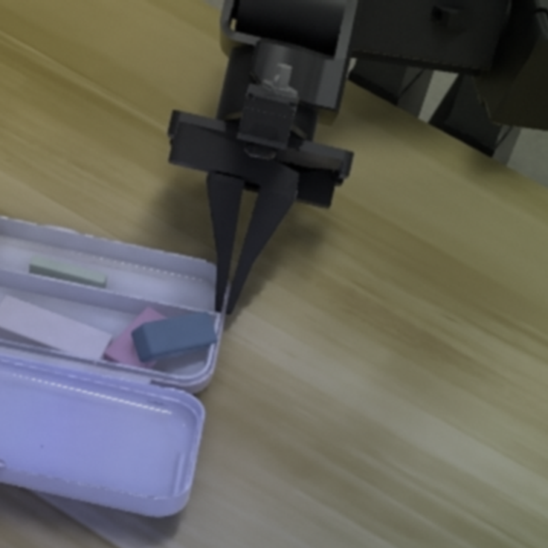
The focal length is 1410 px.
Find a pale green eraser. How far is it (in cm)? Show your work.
Position in the image: (41, 267)
Opposite edges: (30, 263), (106, 283)
Size in the image = sqrt((106 - 30)**2 + (283 - 263)**2) = 79 px
True size ~ 4.3 cm
Depth = focal length * true size / size in the image = 1410 * 4.3 / 79 = 76.7 cm
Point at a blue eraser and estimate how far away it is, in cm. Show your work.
Position in the image: (196, 336)
Opposite edges: (134, 344), (213, 329)
Size in the image = sqrt((213 - 134)**2 + (344 - 329)**2) = 80 px
True size ~ 4.5 cm
Depth = focal length * true size / size in the image = 1410 * 4.5 / 80 = 79.3 cm
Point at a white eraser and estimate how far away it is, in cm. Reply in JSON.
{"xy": [9, 313], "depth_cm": 76.4}
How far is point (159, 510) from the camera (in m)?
0.68
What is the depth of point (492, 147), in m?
1.19
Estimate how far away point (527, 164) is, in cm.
209.8
